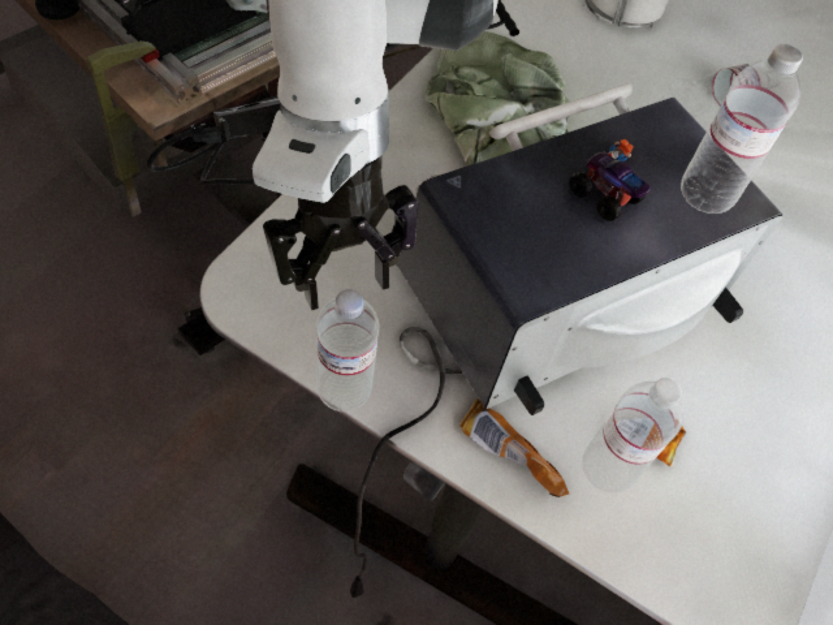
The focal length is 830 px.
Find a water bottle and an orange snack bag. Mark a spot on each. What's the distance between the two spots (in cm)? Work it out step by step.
Water bottle: at (611, 455), depth ~ 86.9 cm
Orange snack bag: at (492, 432), depth ~ 94.5 cm
Difference across the image ~ 11.7 cm
Depth difference = 94.5 - 86.9 = 7.6 cm
Total distance = sqrt(difference across the image**2 + depth difference**2) = sqrt(11.7**2 + 7.6**2) = 14.0 cm
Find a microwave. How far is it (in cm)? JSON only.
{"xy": [532, 271], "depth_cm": 84.0}
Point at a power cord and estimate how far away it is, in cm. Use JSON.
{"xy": [358, 587], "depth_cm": 141.1}
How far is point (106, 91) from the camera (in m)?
1.17
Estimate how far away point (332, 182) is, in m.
0.63
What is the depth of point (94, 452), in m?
1.68
